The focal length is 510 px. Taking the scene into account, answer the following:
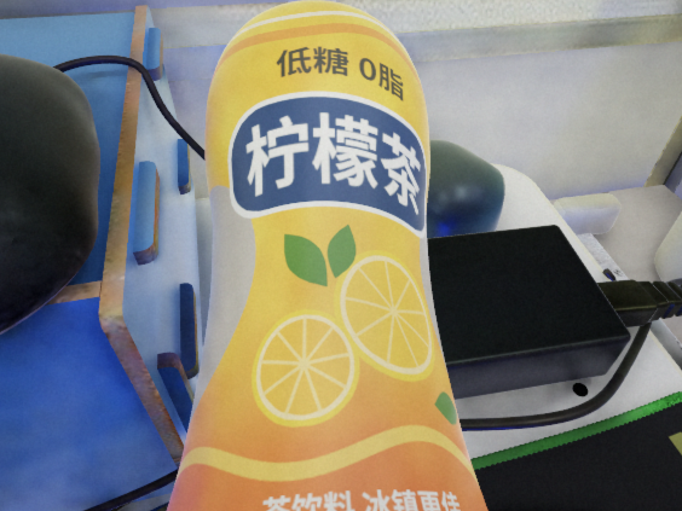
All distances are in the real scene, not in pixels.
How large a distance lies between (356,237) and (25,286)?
7.1cm

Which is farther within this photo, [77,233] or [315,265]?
[77,233]

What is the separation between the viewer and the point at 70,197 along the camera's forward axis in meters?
0.127

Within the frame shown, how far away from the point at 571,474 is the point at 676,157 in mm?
349

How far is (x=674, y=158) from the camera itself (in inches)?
17.03

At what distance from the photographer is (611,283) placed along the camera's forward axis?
0.804 feet

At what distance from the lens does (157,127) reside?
0.222m

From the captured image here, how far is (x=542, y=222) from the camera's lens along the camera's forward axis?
315mm

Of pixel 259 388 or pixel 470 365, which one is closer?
pixel 259 388

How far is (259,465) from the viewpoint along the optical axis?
0.081 m

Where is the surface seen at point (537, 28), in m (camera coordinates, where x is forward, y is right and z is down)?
(0.317, 0.124, -0.143)

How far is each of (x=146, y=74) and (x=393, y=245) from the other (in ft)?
0.467

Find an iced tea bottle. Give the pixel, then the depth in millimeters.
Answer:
(351, 312), 98 millimeters

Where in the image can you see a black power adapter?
(489,291)

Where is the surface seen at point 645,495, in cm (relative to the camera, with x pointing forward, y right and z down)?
(19.9, 12.2, 9.6)

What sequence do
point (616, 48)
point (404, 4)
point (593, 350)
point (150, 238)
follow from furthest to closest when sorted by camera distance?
1. point (616, 48)
2. point (404, 4)
3. point (593, 350)
4. point (150, 238)

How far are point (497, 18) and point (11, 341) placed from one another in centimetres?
30.3

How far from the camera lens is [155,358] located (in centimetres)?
14.8

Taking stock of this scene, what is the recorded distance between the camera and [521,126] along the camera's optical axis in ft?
1.221
